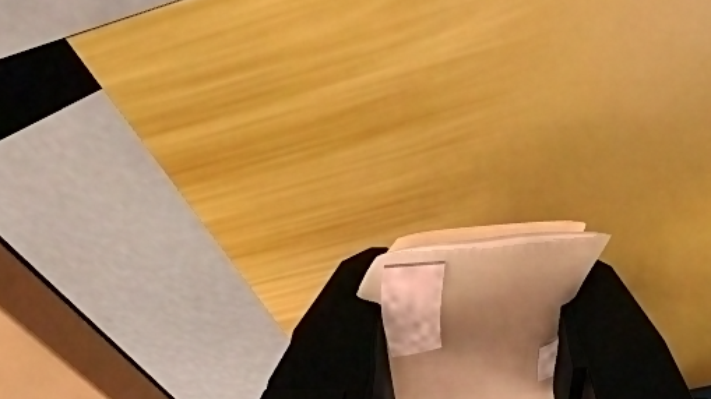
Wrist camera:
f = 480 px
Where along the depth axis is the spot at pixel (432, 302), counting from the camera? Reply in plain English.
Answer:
From where the picture was taken, the spot at pixel (432, 302) is about 3.5 inches away.
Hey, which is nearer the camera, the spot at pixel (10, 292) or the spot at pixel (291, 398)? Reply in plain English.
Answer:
Of the two, the spot at pixel (10, 292) and the spot at pixel (291, 398), the one nearest the camera is the spot at pixel (291, 398).
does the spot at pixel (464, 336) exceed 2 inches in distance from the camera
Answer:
Yes.
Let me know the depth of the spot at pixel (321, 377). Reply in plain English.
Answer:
Measured from the camera, the spot at pixel (321, 377) is 3.3 inches away.
